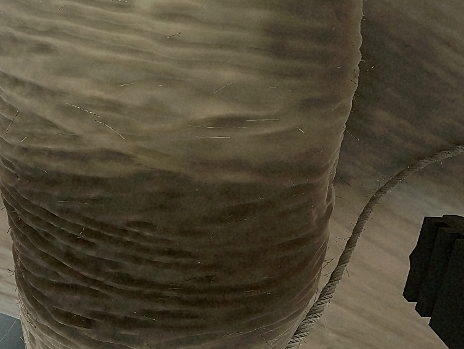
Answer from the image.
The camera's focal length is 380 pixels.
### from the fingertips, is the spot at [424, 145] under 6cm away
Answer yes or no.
No.

